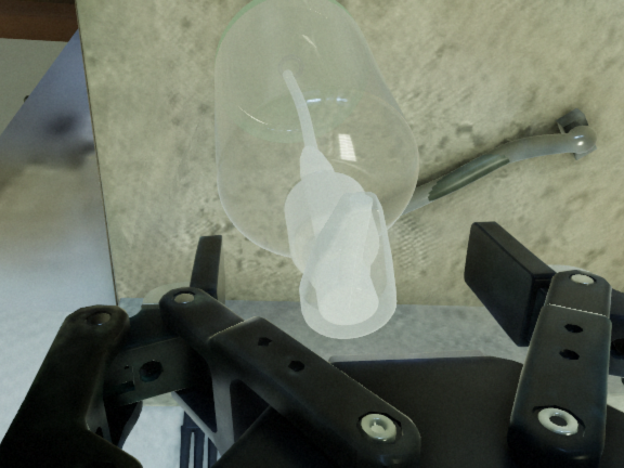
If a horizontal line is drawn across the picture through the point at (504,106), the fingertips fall below it.
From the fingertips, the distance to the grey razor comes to 7 in.
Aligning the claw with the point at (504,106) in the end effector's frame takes 5 in to the right and 1 in up.
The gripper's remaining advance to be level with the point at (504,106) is 5 in.
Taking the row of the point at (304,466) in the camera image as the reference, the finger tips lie above it.
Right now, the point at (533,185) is 8 in from the gripper tips.
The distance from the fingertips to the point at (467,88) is 6 in.
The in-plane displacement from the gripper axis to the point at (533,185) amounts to 6 in to the right and 1 in down.
